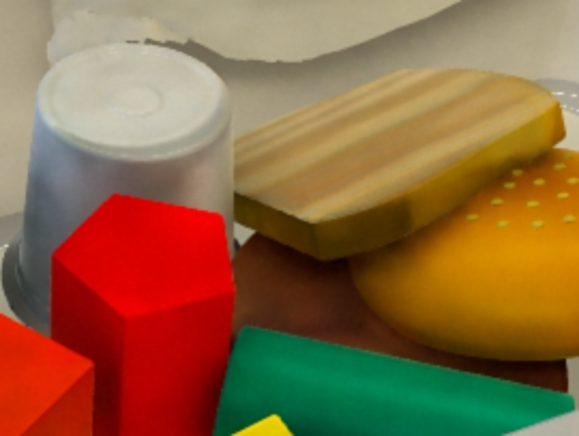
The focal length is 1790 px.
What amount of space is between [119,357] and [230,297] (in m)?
0.021

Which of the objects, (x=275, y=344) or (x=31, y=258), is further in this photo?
(x=31, y=258)

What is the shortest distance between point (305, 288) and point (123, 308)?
6.5 cm

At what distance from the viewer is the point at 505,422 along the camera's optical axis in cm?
30.2

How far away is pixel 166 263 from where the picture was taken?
11.89 inches

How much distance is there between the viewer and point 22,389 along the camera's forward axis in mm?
282

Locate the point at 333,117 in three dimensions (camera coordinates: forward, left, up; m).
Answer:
(0.386, -0.009, 0.022)

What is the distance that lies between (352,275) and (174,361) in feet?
0.199

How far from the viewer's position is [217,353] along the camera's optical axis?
1.007ft

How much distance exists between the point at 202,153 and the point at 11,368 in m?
0.062

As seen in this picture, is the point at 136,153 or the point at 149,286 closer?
the point at 149,286

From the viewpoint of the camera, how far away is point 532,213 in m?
0.343

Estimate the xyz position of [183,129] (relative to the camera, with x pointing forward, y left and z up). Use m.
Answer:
(0.330, 0.020, 0.016)

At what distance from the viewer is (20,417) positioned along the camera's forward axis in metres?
0.277

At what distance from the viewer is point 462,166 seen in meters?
0.344

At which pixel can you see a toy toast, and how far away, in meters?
[419,140], 0.360 meters

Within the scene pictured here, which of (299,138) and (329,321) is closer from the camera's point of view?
(329,321)

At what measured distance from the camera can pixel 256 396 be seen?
0.304m
